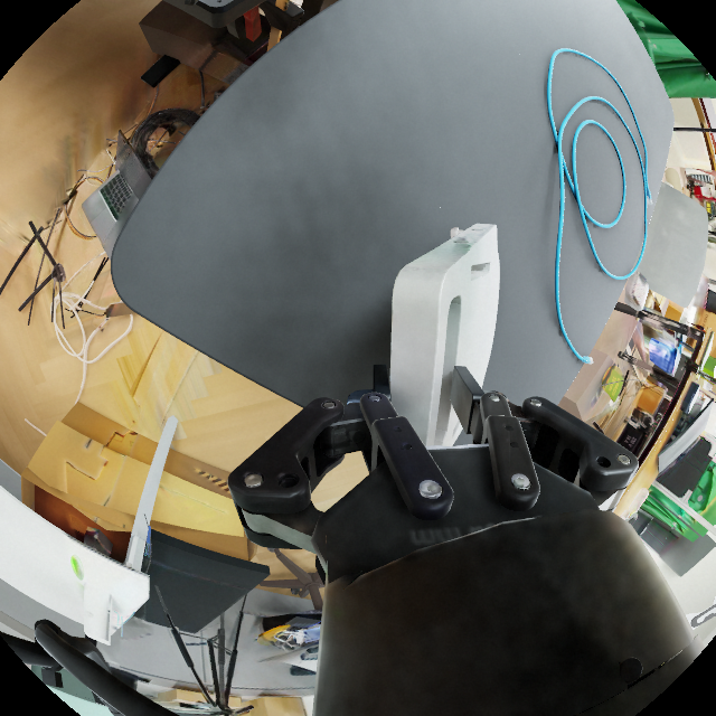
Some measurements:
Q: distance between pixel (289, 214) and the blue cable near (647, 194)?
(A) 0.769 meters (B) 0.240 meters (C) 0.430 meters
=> A
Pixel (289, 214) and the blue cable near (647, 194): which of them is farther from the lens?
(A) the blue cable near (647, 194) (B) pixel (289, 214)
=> A
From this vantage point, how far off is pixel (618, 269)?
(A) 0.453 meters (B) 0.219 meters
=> A
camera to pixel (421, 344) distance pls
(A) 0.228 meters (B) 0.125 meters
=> B
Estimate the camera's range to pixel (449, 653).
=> 0.024 meters
